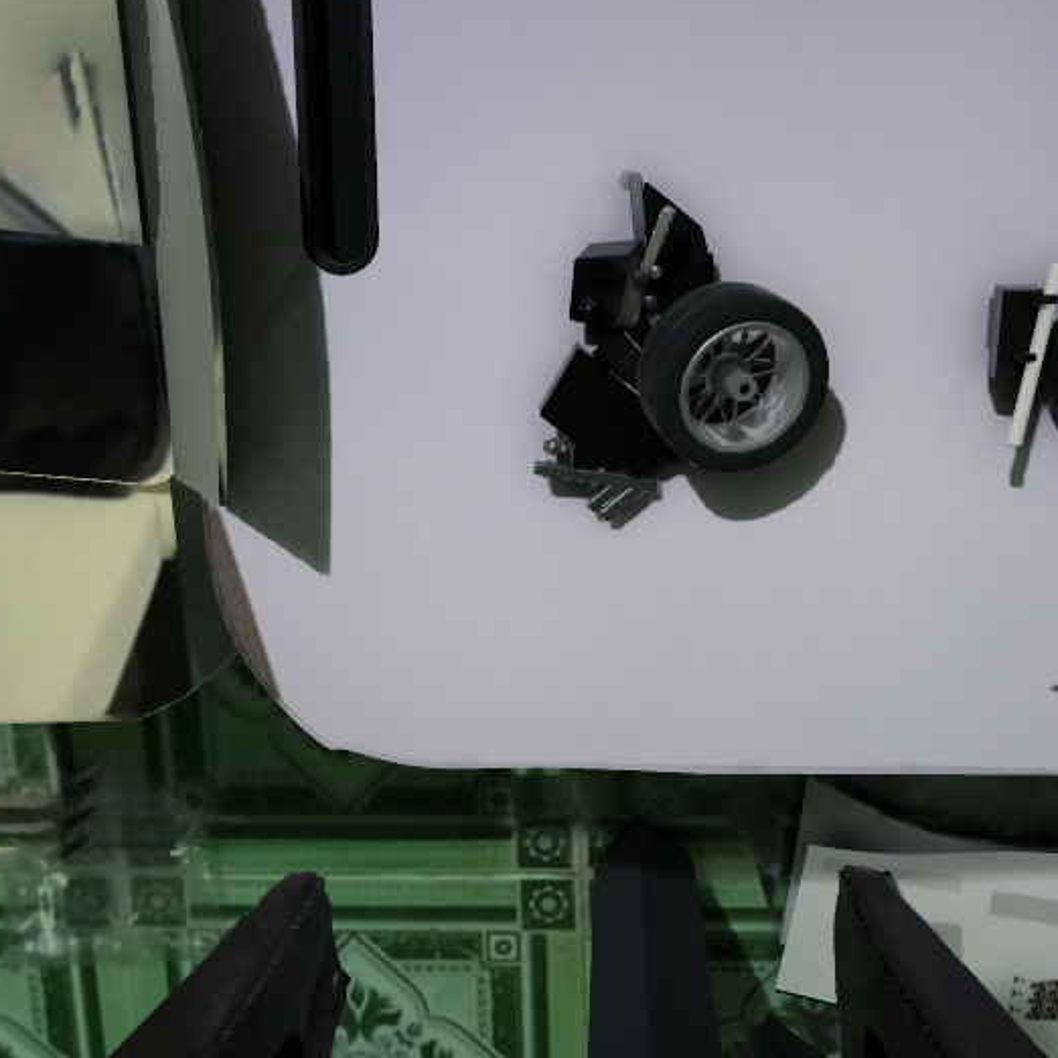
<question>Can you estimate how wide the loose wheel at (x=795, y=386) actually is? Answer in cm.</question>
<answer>roughly 4.8 cm</answer>
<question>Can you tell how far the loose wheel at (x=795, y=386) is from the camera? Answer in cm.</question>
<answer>Roughly 23.4 cm.</answer>
